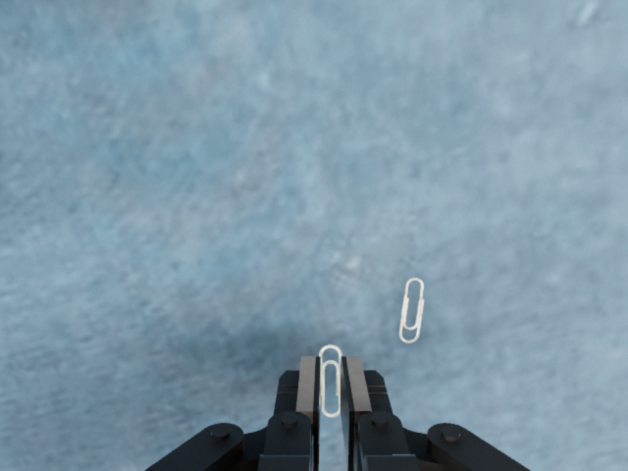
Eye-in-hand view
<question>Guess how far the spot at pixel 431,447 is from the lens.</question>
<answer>15.5 centimetres</answer>
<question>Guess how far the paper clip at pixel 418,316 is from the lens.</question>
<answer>23.6 centimetres</answer>
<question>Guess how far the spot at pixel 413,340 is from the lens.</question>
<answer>23.9 centimetres</answer>
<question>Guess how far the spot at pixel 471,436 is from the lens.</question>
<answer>15.7 centimetres</answer>
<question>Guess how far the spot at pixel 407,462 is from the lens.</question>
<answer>13.9 centimetres</answer>
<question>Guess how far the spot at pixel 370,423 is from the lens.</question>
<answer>16.3 centimetres</answer>
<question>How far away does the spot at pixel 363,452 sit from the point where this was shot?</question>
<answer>15.0 centimetres</answer>
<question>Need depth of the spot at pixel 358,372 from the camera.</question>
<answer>19.2 centimetres</answer>
